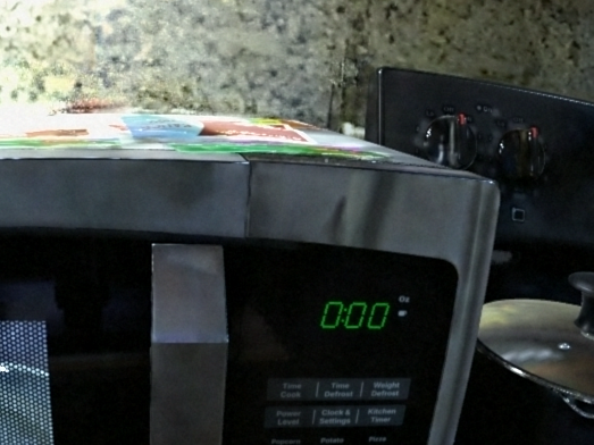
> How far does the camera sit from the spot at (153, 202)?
0.213 m
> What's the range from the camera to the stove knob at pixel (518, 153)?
0.562 m
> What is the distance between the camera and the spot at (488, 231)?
0.245 m
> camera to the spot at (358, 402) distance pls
0.251 m
